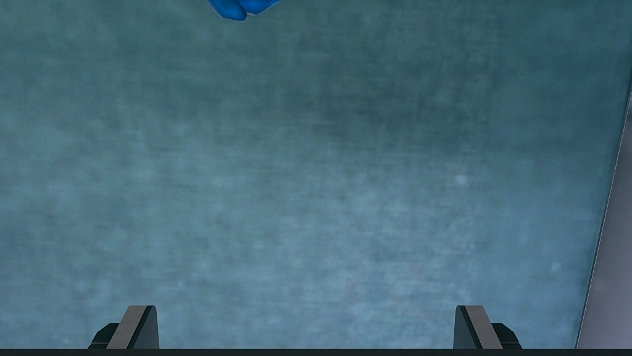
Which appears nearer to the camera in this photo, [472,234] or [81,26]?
[81,26]

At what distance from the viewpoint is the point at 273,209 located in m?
0.354

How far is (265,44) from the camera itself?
1.084 feet

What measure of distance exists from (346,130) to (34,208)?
0.160 metres

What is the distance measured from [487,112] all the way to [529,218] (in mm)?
60

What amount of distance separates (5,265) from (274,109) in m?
0.161

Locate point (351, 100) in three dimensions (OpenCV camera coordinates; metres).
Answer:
(0.017, -0.037, 0.338)

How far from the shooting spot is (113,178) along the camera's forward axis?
0.349 meters

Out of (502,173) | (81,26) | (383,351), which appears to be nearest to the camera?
(383,351)

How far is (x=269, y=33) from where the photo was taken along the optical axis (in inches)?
12.95

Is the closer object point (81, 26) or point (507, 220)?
point (81, 26)

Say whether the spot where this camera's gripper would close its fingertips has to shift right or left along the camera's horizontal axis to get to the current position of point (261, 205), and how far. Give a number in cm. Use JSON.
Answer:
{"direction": "left", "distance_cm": 2.4}

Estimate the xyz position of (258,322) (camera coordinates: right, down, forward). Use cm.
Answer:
(-3.0, 7.6, 37.2)

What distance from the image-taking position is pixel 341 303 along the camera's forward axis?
14.53 inches

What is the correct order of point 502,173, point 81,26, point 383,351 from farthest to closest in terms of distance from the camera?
point 502,173, point 81,26, point 383,351

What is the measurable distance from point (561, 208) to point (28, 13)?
27.3 cm

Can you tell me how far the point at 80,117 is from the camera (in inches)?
13.37

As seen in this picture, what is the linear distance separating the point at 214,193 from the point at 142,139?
1.73 inches

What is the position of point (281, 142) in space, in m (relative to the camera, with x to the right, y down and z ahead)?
(-0.017, -0.017, 0.344)

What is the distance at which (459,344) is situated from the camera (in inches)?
7.69

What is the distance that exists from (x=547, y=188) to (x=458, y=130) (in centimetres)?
5.5

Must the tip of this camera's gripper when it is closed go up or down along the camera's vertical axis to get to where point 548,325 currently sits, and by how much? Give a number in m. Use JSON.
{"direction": "down", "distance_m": 0.035}

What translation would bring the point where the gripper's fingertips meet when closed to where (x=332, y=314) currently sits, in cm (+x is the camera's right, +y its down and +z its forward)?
(1.1, 2.8, 16.2)

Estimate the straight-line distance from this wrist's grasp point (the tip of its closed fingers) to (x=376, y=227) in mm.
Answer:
153

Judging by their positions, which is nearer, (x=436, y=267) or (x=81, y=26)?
(x=81, y=26)

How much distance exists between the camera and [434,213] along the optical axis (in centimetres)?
35.5

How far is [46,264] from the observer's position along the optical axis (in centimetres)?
36.2
